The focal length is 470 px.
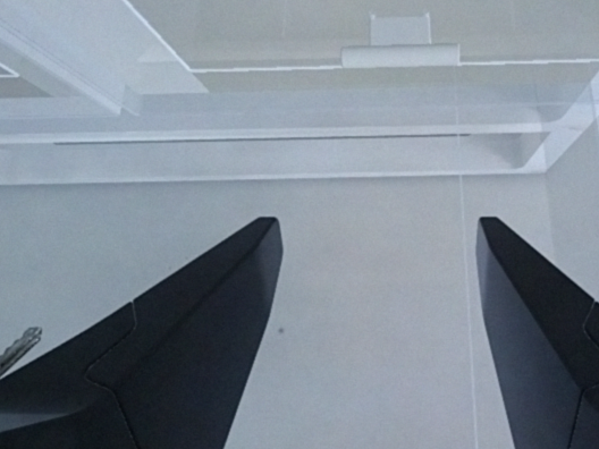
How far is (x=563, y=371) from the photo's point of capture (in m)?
0.055

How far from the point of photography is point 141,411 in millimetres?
68

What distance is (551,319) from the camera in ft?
0.202

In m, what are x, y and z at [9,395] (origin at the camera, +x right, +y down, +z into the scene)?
(-0.030, 0.018, 0.065)

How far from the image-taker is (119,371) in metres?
0.066

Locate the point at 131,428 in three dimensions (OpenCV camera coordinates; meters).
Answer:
(-0.018, 0.023, 0.067)

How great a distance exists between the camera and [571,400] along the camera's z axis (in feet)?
0.176

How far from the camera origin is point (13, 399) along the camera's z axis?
0.064 metres

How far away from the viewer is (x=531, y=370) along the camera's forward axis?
6.7 centimetres

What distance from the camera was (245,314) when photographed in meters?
0.093

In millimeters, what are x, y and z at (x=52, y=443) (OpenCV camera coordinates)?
(-22, 20, 56)

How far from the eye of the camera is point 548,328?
6.0 centimetres
